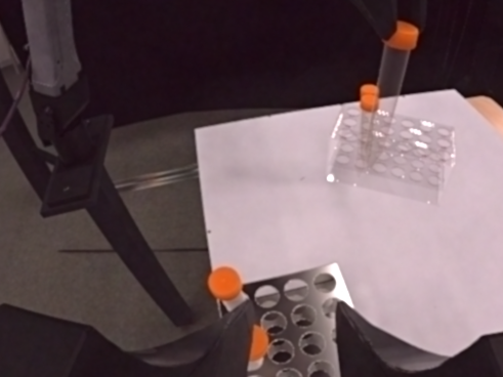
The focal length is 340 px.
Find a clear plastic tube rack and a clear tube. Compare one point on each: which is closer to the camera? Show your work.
Clear plastic tube rack: at (387, 170), depth ~ 41.7 cm
Clear tube: at (394, 61), depth ~ 19.4 cm
Comparison: 19.4 < 41.7
Closer to the camera: clear tube
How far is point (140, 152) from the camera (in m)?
1.554
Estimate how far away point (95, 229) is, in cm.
121.7
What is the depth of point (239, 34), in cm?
119.4
